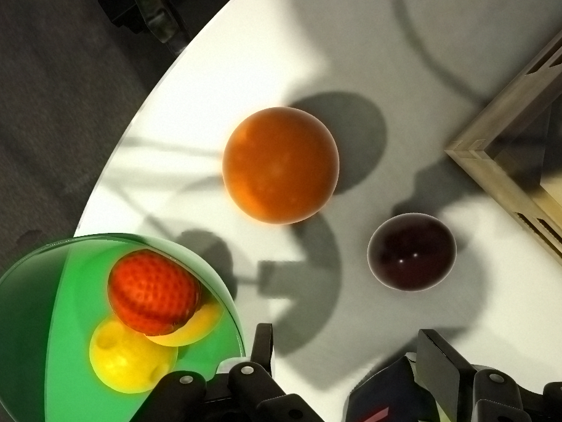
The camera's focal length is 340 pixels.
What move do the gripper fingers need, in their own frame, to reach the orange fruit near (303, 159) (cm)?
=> left by 1.7 cm / up by 8.5 cm / forward by 3.0 cm
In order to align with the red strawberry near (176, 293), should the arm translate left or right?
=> left
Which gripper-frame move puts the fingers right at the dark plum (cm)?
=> right by 4.6 cm / up by 2.8 cm / forward by 5.3 cm
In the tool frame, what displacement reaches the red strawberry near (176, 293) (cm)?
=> left by 8.3 cm / up by 1.7 cm / forward by 1.5 cm
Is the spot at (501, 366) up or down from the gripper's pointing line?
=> down
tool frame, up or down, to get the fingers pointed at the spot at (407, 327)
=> down
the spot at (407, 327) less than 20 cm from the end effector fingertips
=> yes
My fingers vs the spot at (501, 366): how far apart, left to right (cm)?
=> right by 15.2 cm
